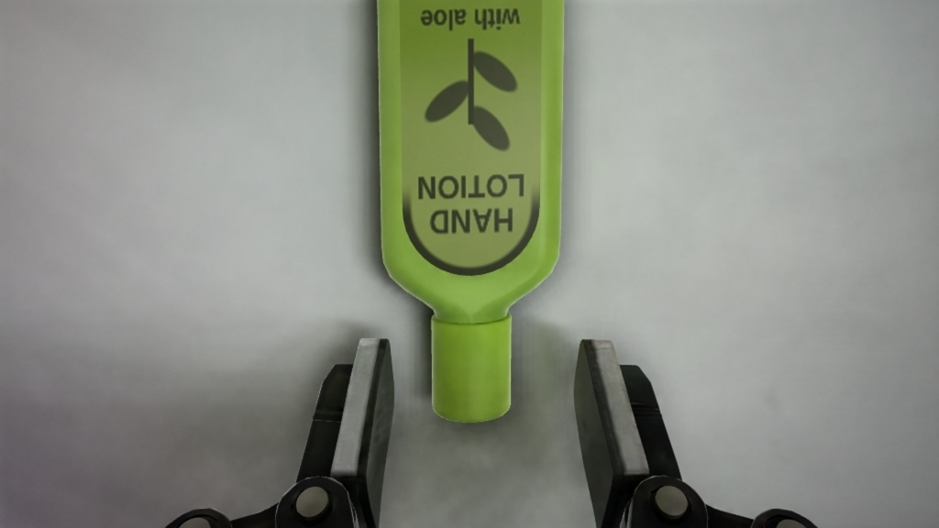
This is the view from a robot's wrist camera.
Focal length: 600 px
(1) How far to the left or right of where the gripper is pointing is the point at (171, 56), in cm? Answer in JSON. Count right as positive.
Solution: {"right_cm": -7.7}
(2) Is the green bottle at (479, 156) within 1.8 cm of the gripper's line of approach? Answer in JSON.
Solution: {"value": false}
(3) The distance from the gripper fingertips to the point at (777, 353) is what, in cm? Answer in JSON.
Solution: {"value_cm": 8.1}
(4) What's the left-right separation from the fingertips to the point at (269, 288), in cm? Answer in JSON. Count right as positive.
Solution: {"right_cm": -5.6}
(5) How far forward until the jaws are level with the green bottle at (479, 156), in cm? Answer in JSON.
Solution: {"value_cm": 1.8}
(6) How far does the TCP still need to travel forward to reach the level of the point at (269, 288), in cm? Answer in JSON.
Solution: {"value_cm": 1.9}
